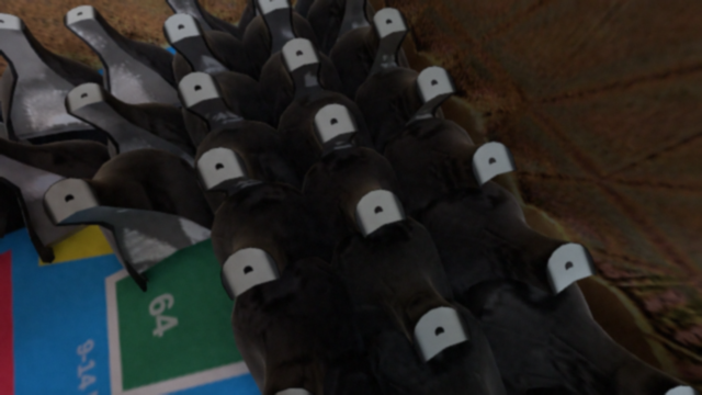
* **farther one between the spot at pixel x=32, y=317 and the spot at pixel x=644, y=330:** The spot at pixel x=32, y=317.
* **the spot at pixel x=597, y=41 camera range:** 7 centimetres.
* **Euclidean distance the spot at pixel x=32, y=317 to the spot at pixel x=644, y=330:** 26 centimetres.
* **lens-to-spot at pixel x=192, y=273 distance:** 13 centimetres.
